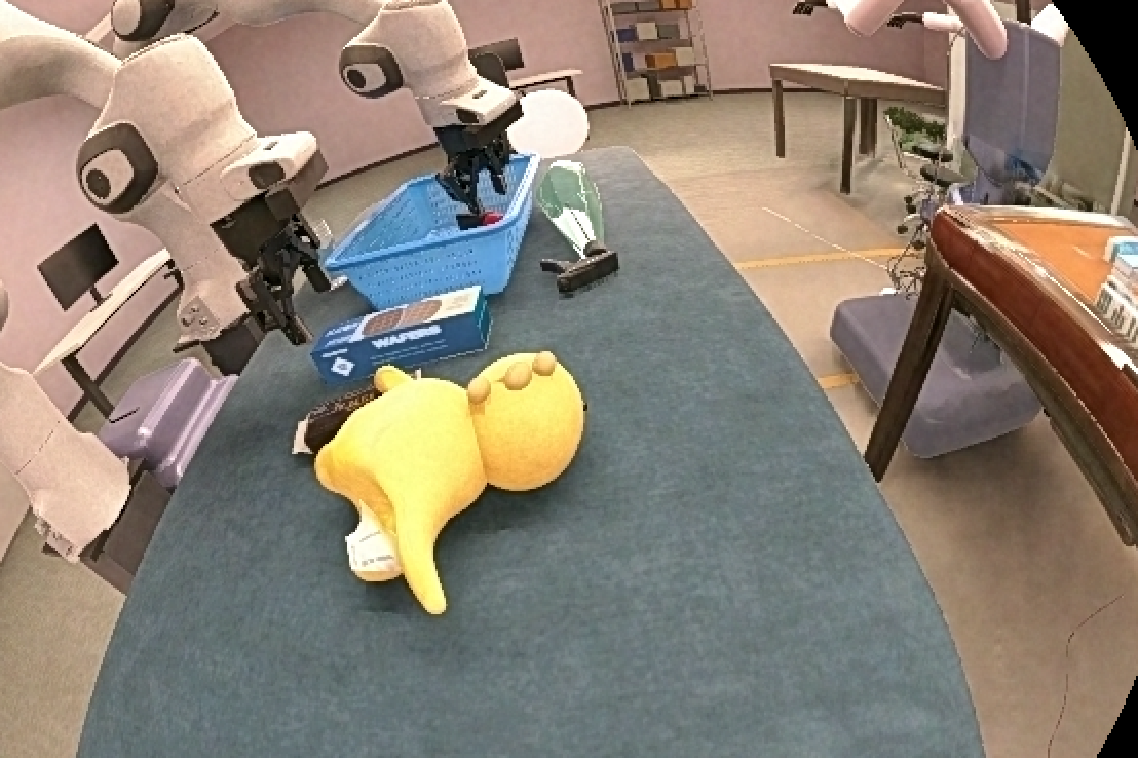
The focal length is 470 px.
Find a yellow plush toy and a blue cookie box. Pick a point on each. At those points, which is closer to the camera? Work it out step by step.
Yellow plush toy: at (403, 436), depth ≈ 28.2 cm
Blue cookie box: at (467, 327), depth ≈ 47.8 cm
Depths: 28.2 < 47.8
Answer: yellow plush toy
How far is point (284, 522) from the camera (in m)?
0.387
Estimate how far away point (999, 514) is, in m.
0.751
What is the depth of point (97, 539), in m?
0.430
